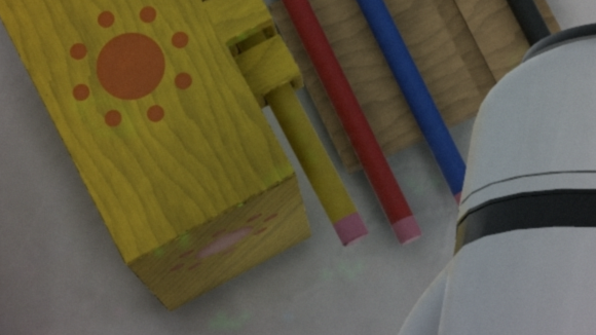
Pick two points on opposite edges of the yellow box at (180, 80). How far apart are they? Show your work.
Physical size: about 7.2 cm
Opposite edges: (63, 141), (276, 31)
Size in the image = sqrt((276 - 63)^2 + (141 - 31)^2) = 240 px
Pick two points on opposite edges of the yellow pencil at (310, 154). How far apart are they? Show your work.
Physical size: about 5.1 cm
Opposite edges: (276, 88), (357, 242)
Size in the image = sqrt((357 - 276)^2 + (242 - 88)^2) = 174 px
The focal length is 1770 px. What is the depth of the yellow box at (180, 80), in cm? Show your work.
Depth = focal length * physical size / size in the image = 1770 * 7.2 / 240 = 53.1 cm
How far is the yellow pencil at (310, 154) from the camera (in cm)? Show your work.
Depth = focal length * physical size / size in the image = 1770 * 5.1 / 174 = 51.9 cm
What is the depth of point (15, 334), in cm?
59.3
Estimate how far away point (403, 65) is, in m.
0.594
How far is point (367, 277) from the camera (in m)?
0.594
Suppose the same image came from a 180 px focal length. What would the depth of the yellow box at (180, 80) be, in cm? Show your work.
Depth = focal length * physical size / size in the image = 180 * 7.2 / 240 = 5.4 cm
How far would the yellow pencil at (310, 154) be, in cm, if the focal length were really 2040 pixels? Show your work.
Depth = focal length * physical size / size in the image = 2040 * 5.1 / 174 = 59.8 cm
